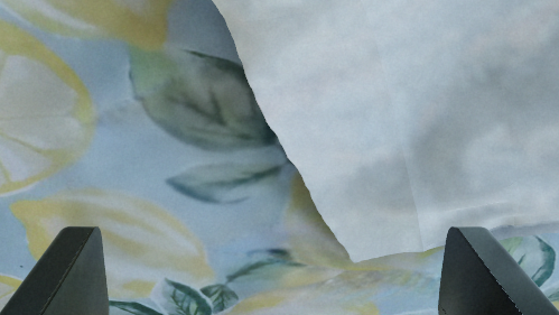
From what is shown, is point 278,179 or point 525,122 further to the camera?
point 278,179

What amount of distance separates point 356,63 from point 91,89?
8.8 centimetres

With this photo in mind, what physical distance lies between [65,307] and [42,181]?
0.137 m

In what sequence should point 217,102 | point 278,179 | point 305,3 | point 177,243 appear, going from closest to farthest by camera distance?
point 305,3 < point 217,102 < point 278,179 < point 177,243

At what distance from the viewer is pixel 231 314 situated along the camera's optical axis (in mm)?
269

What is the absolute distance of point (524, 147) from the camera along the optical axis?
0.633ft

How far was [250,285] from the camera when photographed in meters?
0.255

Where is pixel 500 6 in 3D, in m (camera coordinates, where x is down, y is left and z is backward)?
(-0.043, -0.062, -0.157)

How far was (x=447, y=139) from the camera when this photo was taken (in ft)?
0.617

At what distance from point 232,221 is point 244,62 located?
96 mm

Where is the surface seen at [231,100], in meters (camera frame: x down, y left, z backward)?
(-0.020, 0.017, -0.187)

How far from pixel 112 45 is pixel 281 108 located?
0.189 ft

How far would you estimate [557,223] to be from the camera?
22.8 centimetres

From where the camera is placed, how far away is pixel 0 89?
17.9cm

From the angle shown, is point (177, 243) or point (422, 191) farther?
point (177, 243)

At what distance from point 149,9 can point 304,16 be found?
0.061m

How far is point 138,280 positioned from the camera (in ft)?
0.815

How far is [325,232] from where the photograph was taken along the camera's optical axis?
234mm

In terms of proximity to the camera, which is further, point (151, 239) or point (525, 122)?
point (151, 239)

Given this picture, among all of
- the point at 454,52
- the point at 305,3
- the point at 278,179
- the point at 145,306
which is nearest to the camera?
the point at 305,3

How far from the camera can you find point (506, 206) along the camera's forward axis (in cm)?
21.0

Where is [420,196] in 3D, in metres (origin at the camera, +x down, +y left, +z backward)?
(0.014, -0.051, -0.200)
